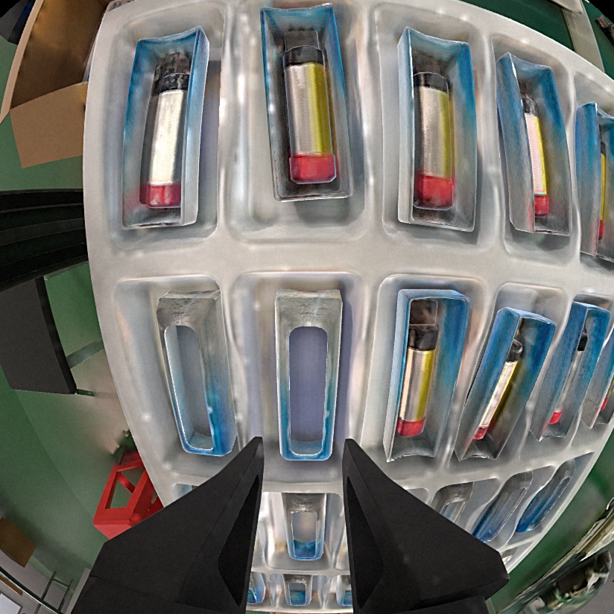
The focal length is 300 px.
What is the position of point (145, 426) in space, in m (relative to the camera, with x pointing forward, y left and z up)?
(0.122, 0.077, -0.055)

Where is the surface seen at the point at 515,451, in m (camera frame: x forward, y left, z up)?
(0.128, -0.118, -0.078)

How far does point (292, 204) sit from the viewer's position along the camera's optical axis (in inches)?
4.53

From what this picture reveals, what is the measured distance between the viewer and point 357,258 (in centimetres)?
10.0

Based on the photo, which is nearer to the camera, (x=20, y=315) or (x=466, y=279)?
(x=466, y=279)

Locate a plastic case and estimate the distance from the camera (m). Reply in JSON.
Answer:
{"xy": [286, 306], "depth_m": 0.108}

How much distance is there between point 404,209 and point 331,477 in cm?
12.5

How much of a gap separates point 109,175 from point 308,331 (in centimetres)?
10.5

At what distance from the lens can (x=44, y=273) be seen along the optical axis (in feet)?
0.816

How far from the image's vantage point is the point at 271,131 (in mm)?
87

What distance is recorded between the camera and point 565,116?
0.085 m

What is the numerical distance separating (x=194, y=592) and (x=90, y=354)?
0.850 meters

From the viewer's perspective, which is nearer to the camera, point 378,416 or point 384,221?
point 384,221

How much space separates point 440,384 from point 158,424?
0.138 metres

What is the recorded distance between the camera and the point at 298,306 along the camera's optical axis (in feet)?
0.355

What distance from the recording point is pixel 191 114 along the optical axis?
8.5 centimetres

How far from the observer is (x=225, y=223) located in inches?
3.79
